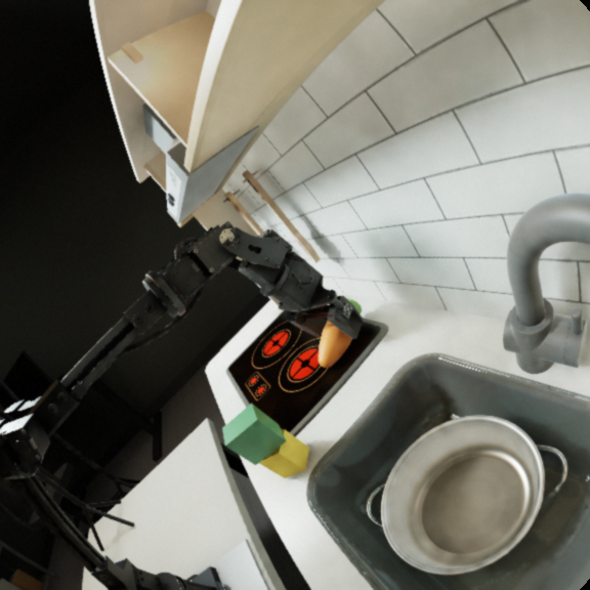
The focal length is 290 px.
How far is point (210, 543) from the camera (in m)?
0.339
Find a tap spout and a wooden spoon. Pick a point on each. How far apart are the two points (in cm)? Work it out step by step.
Tap spout: pixel (531, 234), depth ≈ 9.4 cm
Wooden spoon: pixel (312, 254), depth ≈ 36.4 cm
Difference in the image plane ≈ 8.0 cm
Depth difference = 36.4 - 9.4 = 27.0 cm
Distance = √(difference in the image plane² + depth difference²) = √(8.0² + 27.0²) = 28.2 cm
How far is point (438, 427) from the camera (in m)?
0.189
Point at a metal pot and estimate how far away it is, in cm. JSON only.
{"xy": [461, 499], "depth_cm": 16.3}
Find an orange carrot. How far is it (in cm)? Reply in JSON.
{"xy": [331, 347], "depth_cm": 31.7}
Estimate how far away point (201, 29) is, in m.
0.171
